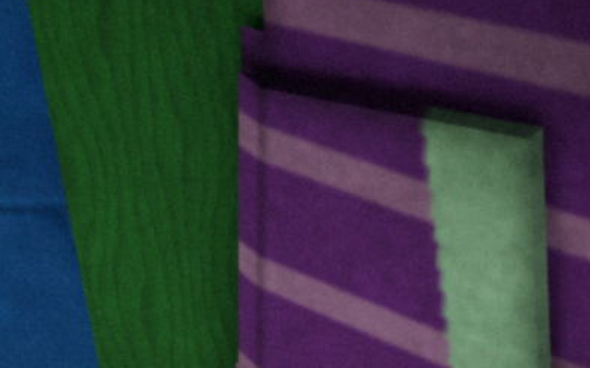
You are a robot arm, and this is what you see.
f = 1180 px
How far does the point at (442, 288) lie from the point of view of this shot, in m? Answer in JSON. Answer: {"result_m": 0.19}
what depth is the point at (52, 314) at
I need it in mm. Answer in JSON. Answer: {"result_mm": 414}
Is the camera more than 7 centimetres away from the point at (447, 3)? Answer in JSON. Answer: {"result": true}
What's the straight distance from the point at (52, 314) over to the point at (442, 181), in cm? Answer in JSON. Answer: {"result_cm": 26}
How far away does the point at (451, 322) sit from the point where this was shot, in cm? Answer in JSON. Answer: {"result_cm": 19}
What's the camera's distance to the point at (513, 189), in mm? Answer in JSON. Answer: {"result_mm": 171}
